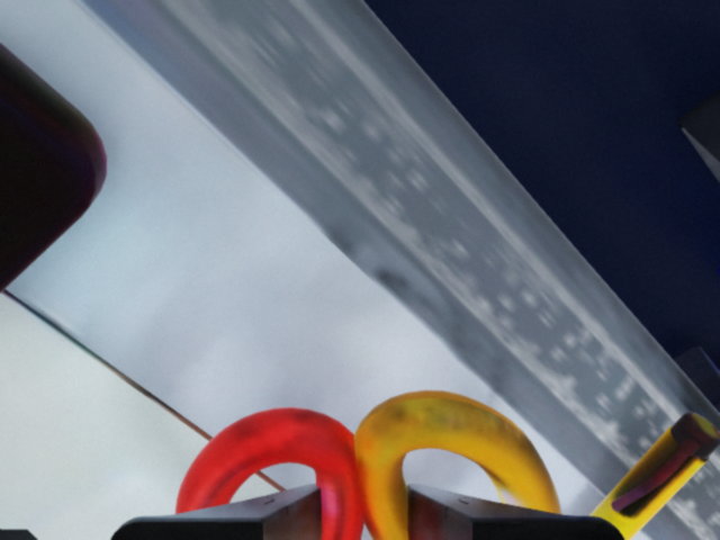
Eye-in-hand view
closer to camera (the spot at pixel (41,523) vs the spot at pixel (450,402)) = the spot at pixel (450,402)
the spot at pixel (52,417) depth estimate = 23 cm
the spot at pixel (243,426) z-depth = 19 cm
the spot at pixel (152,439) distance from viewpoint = 23 cm
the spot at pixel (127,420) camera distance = 23 cm
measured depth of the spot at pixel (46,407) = 23 cm
